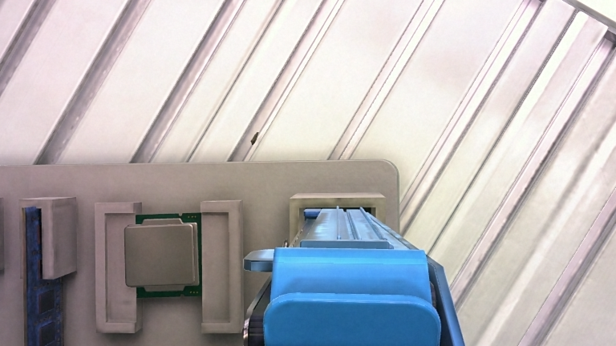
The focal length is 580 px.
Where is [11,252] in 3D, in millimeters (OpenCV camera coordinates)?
(-139, 38, 275)

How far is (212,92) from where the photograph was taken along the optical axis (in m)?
0.28

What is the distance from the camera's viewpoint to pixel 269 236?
26.9 centimetres

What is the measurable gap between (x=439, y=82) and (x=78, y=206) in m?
0.18

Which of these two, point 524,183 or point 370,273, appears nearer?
point 370,273

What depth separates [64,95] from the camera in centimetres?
28.0

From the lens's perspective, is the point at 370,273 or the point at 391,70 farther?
the point at 391,70

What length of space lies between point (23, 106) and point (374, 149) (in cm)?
16.9

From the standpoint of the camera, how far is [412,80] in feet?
0.89

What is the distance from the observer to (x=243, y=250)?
26.9 centimetres

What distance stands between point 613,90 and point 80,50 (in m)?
0.25

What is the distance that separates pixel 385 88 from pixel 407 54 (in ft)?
0.06

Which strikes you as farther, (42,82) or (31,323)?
(42,82)

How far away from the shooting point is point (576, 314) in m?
0.27

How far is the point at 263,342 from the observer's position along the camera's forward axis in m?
0.06

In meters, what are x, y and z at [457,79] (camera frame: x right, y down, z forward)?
(0.069, -0.043, 0.270)

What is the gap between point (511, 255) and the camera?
0.27m

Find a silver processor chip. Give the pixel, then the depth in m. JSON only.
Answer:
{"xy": [154, 252], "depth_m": 0.259}
